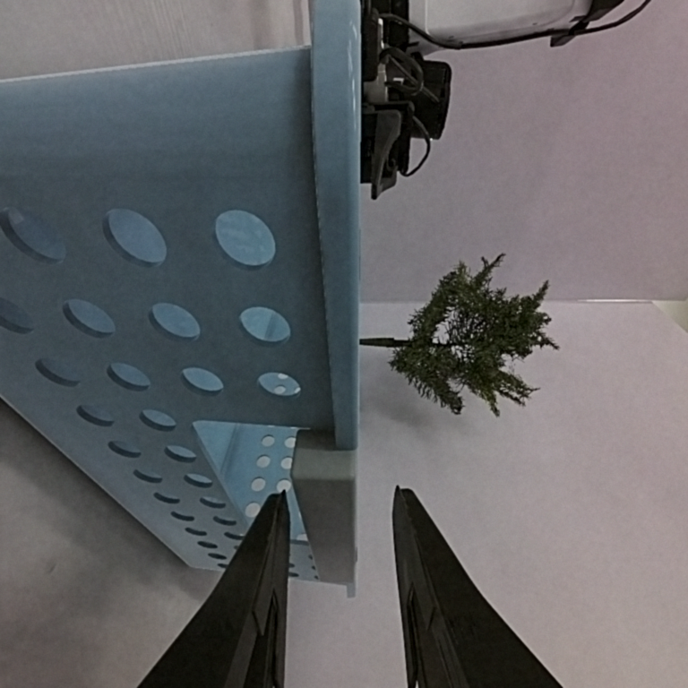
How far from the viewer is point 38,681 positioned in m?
0.090

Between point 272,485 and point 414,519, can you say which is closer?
point 414,519

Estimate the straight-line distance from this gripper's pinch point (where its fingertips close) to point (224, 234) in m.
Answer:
0.176

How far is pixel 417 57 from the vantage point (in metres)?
0.378

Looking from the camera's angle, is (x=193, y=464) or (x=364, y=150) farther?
(x=364, y=150)

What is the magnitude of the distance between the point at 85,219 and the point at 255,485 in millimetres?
275

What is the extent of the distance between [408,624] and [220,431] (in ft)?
0.509

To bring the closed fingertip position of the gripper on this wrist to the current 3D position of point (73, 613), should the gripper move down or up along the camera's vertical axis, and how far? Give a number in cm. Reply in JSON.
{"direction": "down", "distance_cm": 3.5}

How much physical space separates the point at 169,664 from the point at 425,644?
0.178 ft

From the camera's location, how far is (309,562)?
0.138 metres

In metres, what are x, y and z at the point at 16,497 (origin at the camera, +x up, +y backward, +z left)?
(-0.039, -0.084, 0.083)

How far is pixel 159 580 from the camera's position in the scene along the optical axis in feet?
0.475

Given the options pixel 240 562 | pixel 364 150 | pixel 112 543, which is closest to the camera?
pixel 240 562

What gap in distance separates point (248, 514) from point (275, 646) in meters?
0.208

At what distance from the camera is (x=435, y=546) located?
0.069 metres

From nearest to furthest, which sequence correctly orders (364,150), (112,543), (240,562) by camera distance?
(240,562) → (112,543) → (364,150)

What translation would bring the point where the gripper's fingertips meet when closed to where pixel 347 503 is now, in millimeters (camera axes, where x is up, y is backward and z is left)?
(12, 23, -2)

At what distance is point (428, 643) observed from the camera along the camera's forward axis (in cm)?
7.4

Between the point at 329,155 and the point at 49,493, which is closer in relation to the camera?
the point at 329,155

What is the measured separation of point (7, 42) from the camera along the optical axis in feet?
0.267

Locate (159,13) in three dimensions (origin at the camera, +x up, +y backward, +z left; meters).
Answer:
(0.141, -0.143, 0.079)

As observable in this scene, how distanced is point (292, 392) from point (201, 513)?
14.1 cm

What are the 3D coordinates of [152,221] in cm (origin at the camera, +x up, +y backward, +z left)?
(1.6, -4.4, 2.5)

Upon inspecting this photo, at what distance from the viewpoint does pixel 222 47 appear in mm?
207

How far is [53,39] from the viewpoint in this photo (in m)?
0.093

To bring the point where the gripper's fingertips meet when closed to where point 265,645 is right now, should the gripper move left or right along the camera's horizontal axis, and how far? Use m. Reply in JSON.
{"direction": "left", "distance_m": 0.017}

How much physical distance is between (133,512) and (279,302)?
0.387 feet
